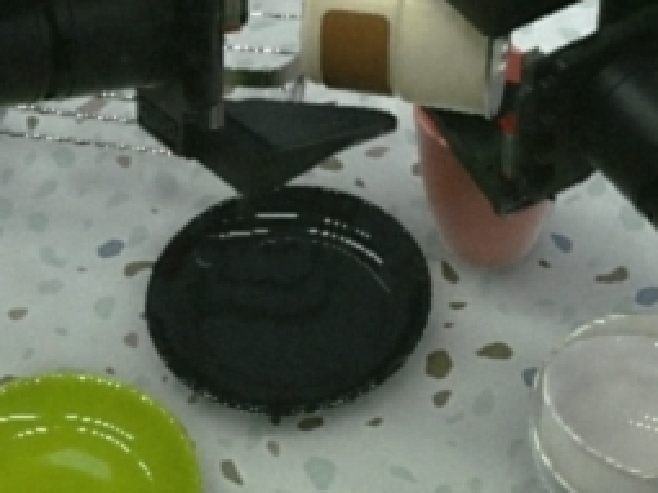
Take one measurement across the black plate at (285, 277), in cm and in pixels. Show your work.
Real size: about 15.2 cm
Edge pixels: (147, 328), (430, 274)
Size in the image = sqrt((430 - 147)^2 + (328 - 274)^2) = 288 px
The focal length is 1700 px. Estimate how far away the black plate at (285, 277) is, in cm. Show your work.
Depth = focal length * real size / size in the image = 1700 * 15.2 / 288 = 89.7 cm
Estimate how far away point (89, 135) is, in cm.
101.3
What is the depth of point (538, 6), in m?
0.679
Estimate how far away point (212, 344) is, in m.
0.896
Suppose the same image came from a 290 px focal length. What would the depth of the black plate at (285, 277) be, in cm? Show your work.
Depth = focal length * real size / size in the image = 290 * 15.2 / 288 = 15.3 cm
